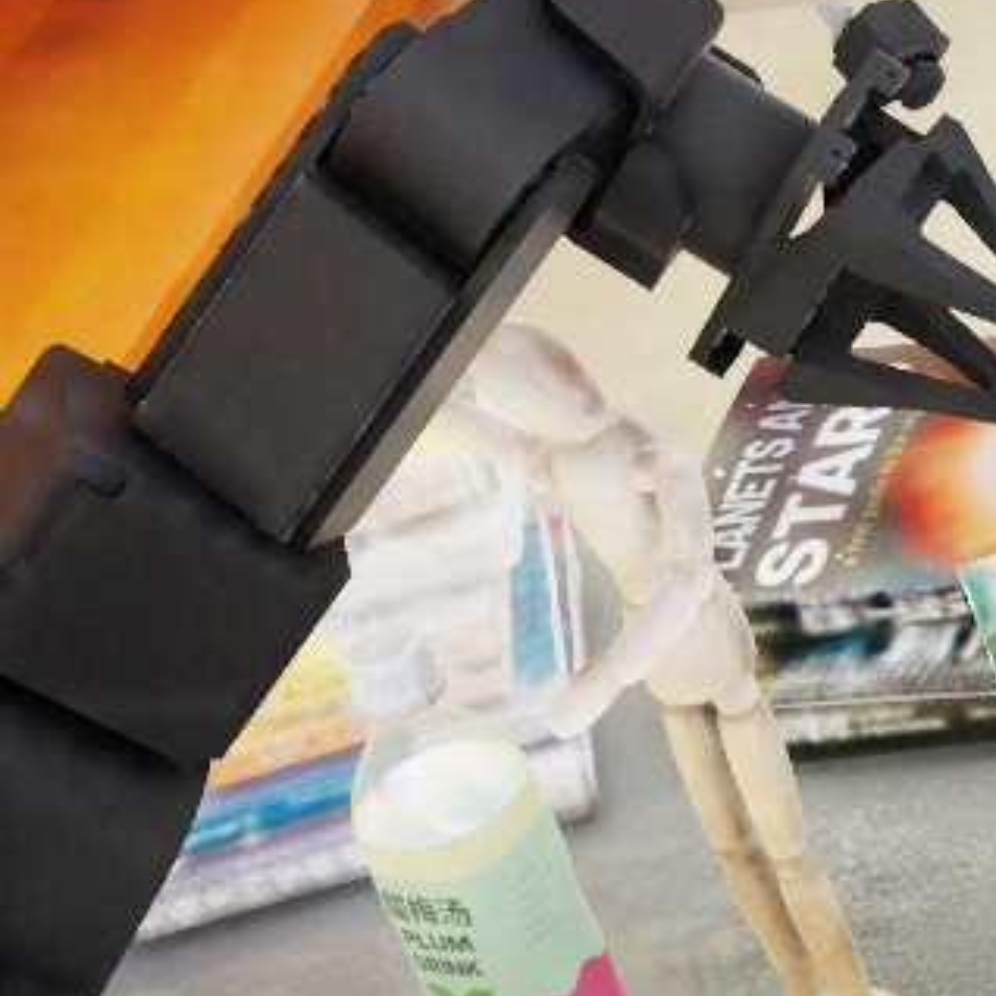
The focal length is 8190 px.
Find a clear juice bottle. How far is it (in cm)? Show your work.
Location: (465, 872)
Opposite edges: (401, 936), (572, 867)
Span in the image = √((572 − 401)² + (936 − 867)²) = 184 px
True span ≈ 6.2 cm
Depth = focal length × true span ÷ span in the image = 8190 × 6.2 ÷ 184 = 276.0 cm
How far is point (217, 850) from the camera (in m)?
3.027
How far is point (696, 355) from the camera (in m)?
2.585
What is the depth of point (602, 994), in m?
2.804
